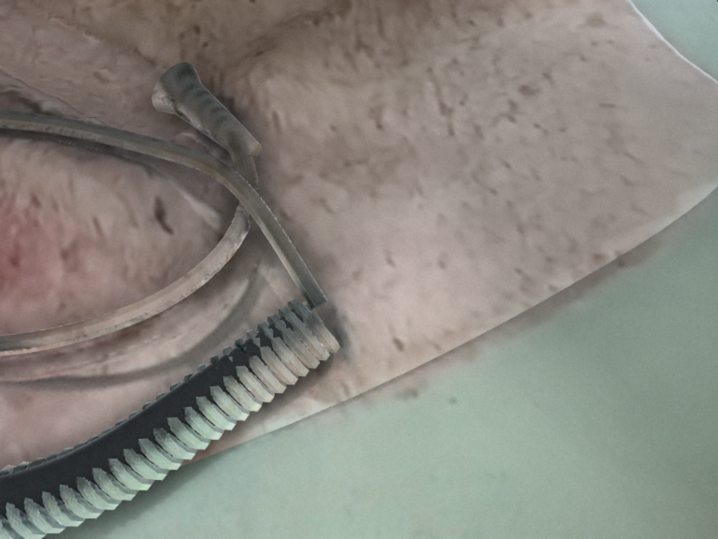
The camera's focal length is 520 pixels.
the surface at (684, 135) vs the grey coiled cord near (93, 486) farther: the surface at (684, 135)
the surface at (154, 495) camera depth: 12.8 cm
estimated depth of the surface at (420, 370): 13.9 cm
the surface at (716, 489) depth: 13.4 cm
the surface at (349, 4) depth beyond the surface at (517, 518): 2.9 cm
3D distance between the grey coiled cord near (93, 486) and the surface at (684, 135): 18.6 cm
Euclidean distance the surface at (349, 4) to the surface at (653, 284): 12.3 cm
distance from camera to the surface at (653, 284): 14.8 cm
